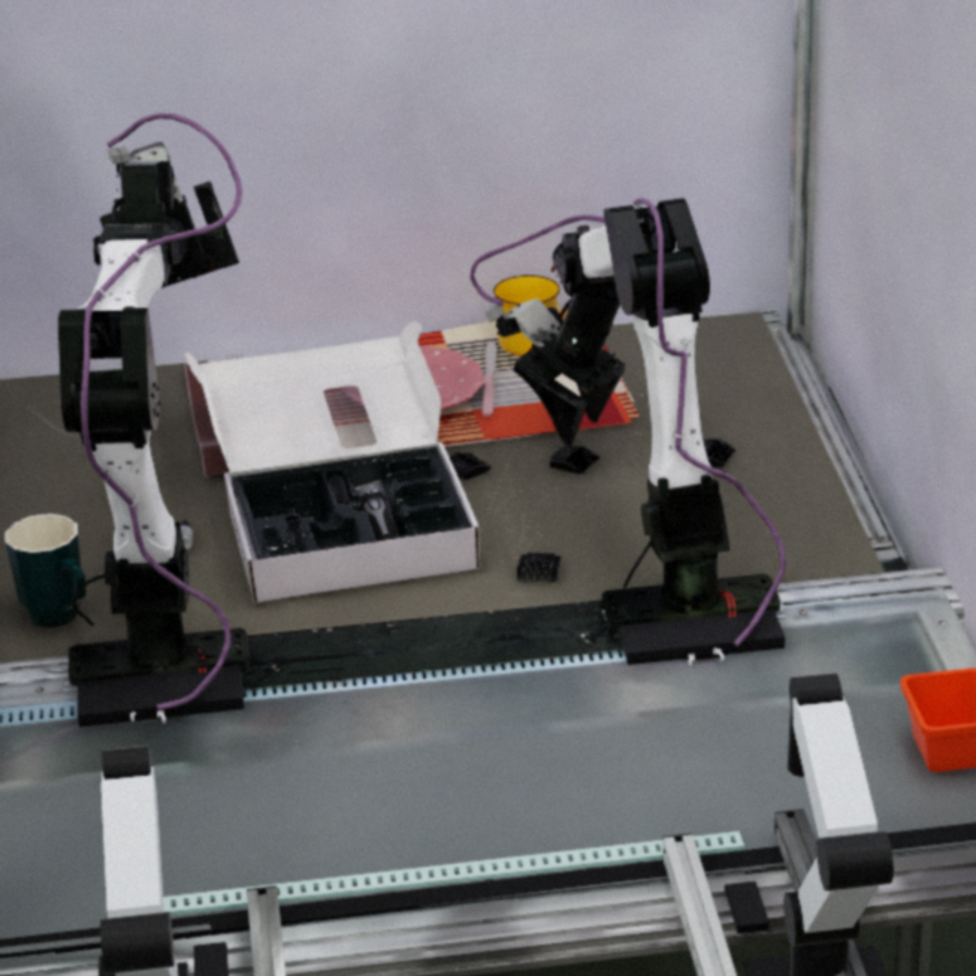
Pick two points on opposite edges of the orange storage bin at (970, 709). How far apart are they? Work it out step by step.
Actual size ≈ 11.1 cm
Edge pixels: (949, 669), (961, 769)
Apparent size = √((961 - 949)² + (769 - 669)²) = 101 px
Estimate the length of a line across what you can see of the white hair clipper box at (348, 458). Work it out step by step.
Actual size ≈ 27.4 cm
Edge pixels: (224, 477), (443, 444)
Apparent size = √((443 - 224)² + (477 - 444)²) = 221 px
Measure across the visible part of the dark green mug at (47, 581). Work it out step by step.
Actual size ≈ 13.1 cm
Edge pixels: (38, 515), (54, 627)
Apparent size = √((54 - 38)² + (627 - 515)²) = 113 px
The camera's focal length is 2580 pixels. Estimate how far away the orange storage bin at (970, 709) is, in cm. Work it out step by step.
Depth = focal length × actual size / apparent size = 2580 × 11.1 / 101 = 283.5 cm
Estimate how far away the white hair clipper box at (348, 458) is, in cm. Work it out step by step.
Depth = focal length × actual size / apparent size = 2580 × 27.4 / 221 = 319.9 cm
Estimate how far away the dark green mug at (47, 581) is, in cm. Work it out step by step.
Depth = focal length × actual size / apparent size = 2580 × 13.1 / 113 = 299.1 cm
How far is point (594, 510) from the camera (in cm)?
319.0
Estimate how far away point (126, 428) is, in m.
2.65
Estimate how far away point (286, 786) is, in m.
2.72
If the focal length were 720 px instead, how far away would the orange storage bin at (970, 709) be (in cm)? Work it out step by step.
Depth = focal length × actual size / apparent size = 720 × 11.1 / 101 = 79.1 cm
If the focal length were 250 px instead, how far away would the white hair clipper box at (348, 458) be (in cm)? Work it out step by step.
Depth = focal length × actual size / apparent size = 250 × 27.4 / 221 = 31.0 cm
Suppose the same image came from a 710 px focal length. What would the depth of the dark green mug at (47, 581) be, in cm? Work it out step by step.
Depth = focal length × actual size / apparent size = 710 × 13.1 / 113 = 82.3 cm
